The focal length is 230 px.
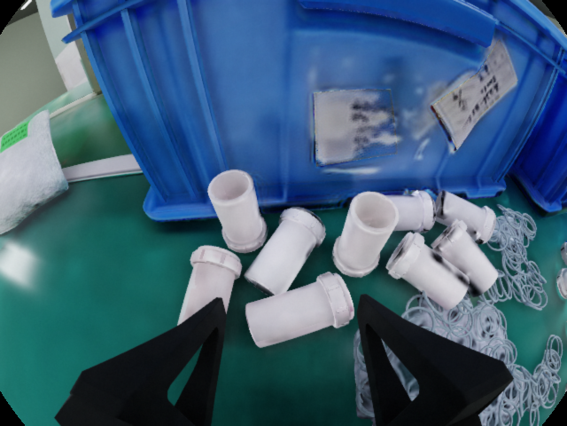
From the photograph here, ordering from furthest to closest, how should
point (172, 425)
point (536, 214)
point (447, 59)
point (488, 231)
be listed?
point (536, 214), point (488, 231), point (447, 59), point (172, 425)

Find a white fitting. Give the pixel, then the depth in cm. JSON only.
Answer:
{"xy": [265, 327], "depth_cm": 9.8}

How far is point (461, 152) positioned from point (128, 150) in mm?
390

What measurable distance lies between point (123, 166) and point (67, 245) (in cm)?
11.4

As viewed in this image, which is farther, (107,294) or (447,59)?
(107,294)

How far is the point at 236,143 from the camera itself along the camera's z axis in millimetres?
131

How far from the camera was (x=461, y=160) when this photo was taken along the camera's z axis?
14.5cm

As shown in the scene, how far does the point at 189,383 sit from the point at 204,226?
112 mm

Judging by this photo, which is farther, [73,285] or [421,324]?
[73,285]

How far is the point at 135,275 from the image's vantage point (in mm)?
140

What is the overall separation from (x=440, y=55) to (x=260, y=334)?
0.566 feet

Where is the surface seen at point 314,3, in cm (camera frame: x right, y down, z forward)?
(1.2, -8.3, 6.4)

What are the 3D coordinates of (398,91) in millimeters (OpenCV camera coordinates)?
(64, -68, 106)

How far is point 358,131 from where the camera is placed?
125mm

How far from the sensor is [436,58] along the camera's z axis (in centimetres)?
8.6

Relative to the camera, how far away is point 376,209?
11.6 centimetres

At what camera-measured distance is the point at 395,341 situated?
0.063m

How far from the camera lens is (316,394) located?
9.4cm
